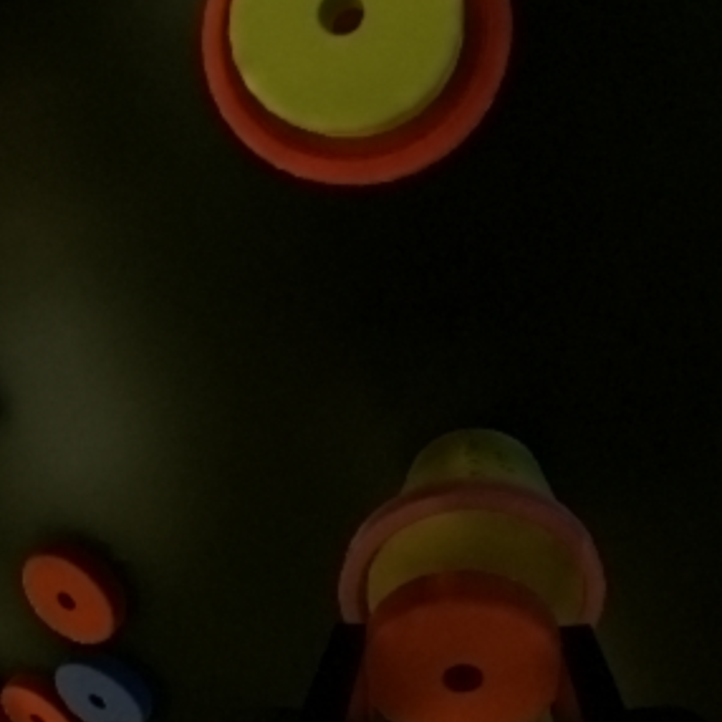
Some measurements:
Which lies at a shorter distance from the camera: point x=223, y=258 or point x=266, y=677?
(1) point x=266, y=677
(2) point x=223, y=258
(2)

Which lies at a shorter distance from the camera: point x=692, y=559 or the small blue disc seen at x=119, y=700?
(1) the small blue disc seen at x=119, y=700
(2) point x=692, y=559
(2)

Which lies at a shorter distance from the camera: the orange disc seen at x=485, y=685 or point x=342, y=425?
(1) the orange disc seen at x=485, y=685
(2) point x=342, y=425
(1)

Which lies at a shorter distance from the camera: point x=501, y=311 or point x=390, y=39?
(1) point x=501, y=311
(2) point x=390, y=39
(2)

Estimate the distance between the camera and point x=321, y=538.
(1) 555 mm
(2) 944 mm
(3) 326 mm
(4) 192 mm
(4)

